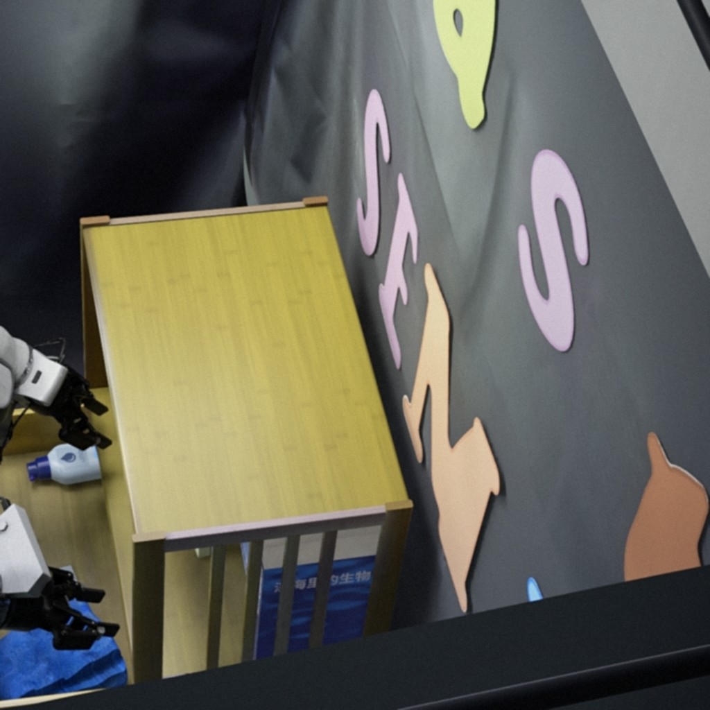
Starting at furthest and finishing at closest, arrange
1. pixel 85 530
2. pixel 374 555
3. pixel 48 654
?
1. pixel 85 530
2. pixel 48 654
3. pixel 374 555

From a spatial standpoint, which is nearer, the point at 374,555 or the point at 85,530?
the point at 374,555

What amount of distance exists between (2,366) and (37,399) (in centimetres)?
7.9

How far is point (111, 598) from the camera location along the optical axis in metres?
3.097

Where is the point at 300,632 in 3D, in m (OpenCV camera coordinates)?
(-0.079, 0.405, 2.840)

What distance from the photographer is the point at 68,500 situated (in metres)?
3.212

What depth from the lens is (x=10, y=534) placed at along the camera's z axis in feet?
8.352

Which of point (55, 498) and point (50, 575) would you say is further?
point (55, 498)

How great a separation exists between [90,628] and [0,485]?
68.3 cm

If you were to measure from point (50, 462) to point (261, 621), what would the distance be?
23.36 inches

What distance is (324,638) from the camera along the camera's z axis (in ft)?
9.408

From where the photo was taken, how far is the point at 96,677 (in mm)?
2954

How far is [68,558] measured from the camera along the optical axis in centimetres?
313.9

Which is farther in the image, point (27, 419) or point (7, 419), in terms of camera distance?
point (27, 419)

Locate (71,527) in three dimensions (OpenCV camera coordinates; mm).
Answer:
(-463, 281, 3178)

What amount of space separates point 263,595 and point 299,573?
6.6cm

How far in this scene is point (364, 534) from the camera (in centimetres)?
275.5

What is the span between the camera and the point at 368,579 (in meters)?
2.770

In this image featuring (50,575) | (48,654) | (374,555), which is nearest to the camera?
(50,575)

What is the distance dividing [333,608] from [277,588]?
11.3 centimetres

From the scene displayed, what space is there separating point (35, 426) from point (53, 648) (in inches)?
16.74

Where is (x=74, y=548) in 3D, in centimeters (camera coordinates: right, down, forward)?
(-45.4, 31.4, 315.2)

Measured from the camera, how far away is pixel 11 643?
2963mm
